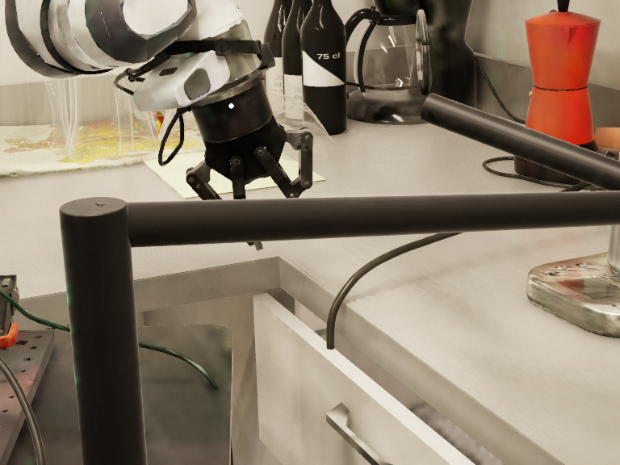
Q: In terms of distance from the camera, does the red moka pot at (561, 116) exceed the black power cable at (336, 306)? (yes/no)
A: Yes
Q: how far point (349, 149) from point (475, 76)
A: approx 35.5cm
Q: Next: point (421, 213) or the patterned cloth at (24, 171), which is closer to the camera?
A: Point (421, 213) is nearer the lens.
